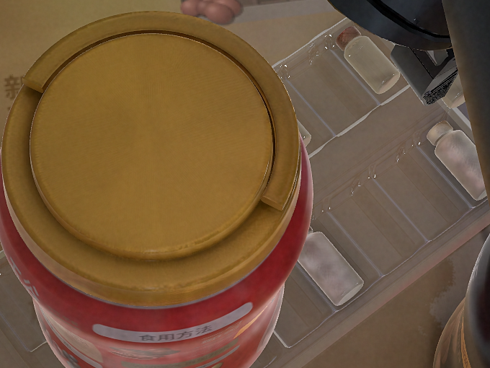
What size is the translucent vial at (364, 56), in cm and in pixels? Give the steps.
Real span ≈ 4.4 cm
Edge pixels: (342, 31), (391, 86)
Apparent span = √((391 − 342)² + (86 − 31)²) = 74 px
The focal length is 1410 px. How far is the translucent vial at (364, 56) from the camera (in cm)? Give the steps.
Depth = focal length × real span / apparent span = 1410 × 4.4 / 74 = 83.8 cm
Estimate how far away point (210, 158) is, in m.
0.571
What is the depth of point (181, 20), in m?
0.597
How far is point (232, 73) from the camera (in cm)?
58.7
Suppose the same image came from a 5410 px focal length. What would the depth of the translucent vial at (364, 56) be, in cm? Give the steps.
Depth = focal length × real span / apparent span = 5410 × 4.4 / 74 = 321.7 cm
